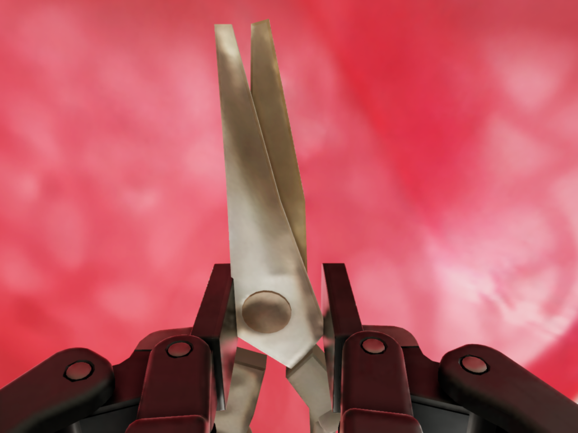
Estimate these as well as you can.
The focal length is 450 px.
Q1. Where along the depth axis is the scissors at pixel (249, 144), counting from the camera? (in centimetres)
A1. It's 11.0 centimetres away.

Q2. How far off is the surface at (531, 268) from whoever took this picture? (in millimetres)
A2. That's 166 millimetres.

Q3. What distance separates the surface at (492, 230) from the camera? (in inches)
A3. 6.4 inches.

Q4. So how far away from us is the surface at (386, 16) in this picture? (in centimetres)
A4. 13.8 centimetres or so.

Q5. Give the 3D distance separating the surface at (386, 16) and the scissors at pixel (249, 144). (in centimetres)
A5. Estimated: 6.5 centimetres.

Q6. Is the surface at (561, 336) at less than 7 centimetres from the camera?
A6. no

